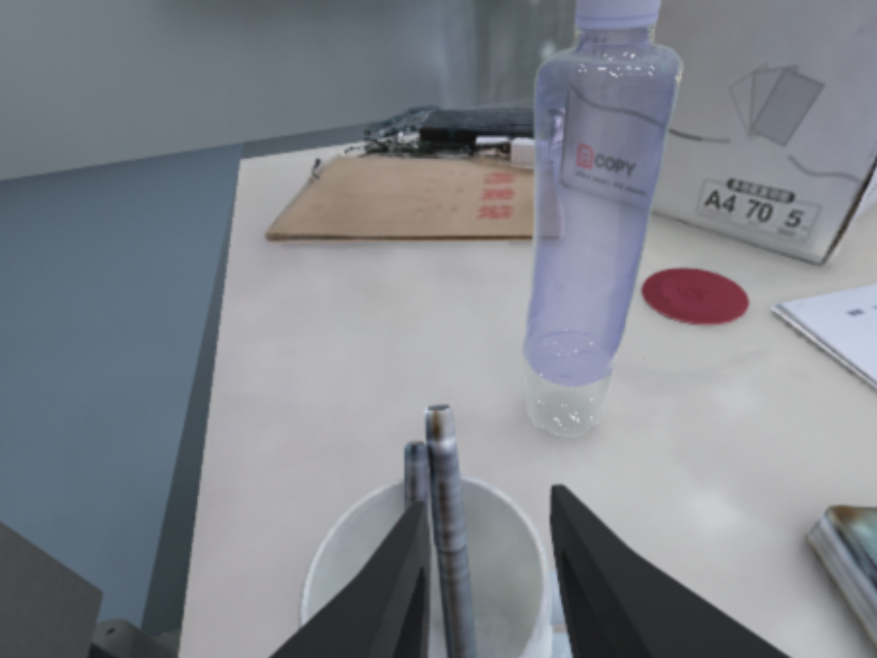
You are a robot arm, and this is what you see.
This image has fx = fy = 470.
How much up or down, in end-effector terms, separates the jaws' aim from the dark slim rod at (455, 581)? I'd say 68 millimeters down.
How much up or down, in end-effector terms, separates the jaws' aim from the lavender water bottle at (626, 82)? I'd say 94 millimeters up.
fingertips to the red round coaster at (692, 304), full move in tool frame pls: The fingertips will meet the red round coaster at (692, 304) after a gripper-frame move of 196 millimeters right, 60 millimeters down and 311 millimeters forward.
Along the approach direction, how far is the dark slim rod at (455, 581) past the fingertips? About 34 millimeters, forward only.
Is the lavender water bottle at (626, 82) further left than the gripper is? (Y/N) N
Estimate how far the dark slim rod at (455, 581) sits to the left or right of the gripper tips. From here, 9 millimeters left.
